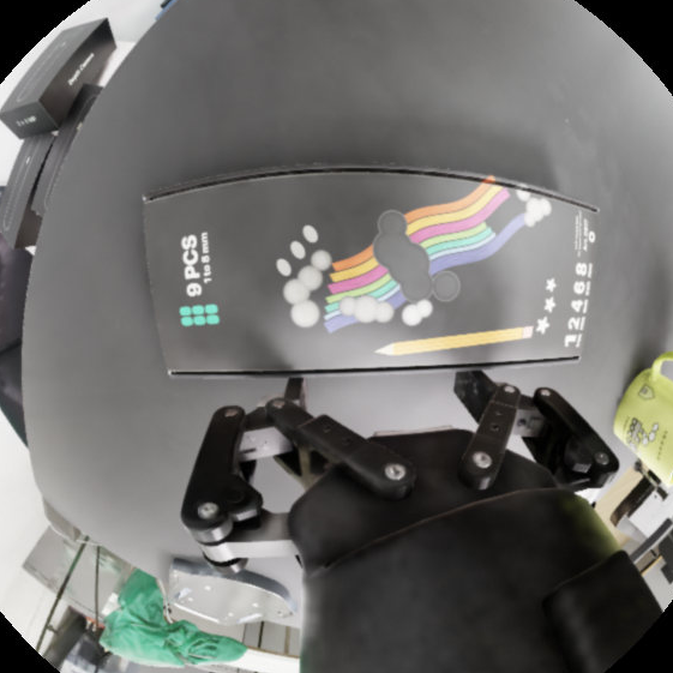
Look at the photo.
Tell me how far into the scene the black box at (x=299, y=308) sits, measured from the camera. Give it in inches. 5.0
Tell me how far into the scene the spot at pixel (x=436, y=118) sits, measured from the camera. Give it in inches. 5.0
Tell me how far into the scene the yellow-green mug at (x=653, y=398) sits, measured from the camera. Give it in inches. 6.0
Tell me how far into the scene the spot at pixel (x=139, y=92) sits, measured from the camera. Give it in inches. 4.4
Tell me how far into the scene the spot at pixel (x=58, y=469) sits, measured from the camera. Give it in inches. 8.5
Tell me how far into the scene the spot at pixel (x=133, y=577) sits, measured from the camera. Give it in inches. 22.4
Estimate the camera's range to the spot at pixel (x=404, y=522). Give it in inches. 2.4
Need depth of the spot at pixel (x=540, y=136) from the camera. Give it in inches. 4.9
